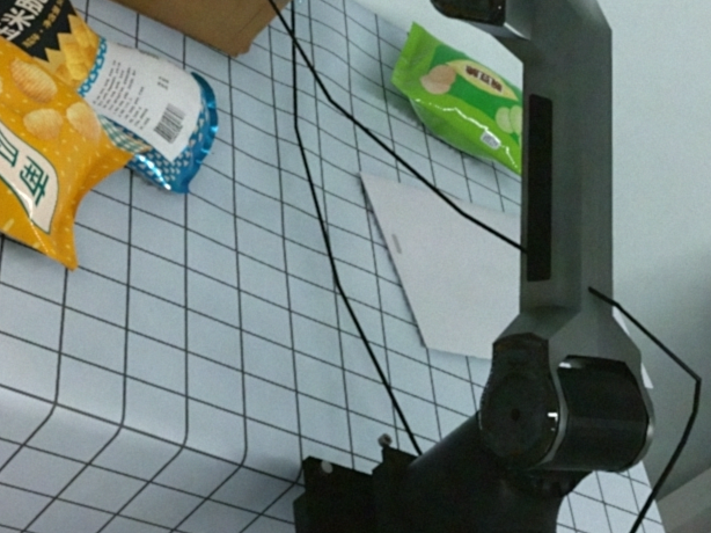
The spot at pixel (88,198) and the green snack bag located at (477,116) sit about 49 cm from each other.
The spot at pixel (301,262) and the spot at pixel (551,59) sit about 37 cm from each other.
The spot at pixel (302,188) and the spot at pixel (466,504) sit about 45 cm from each other.
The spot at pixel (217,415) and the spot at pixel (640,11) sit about 81 cm from each other.
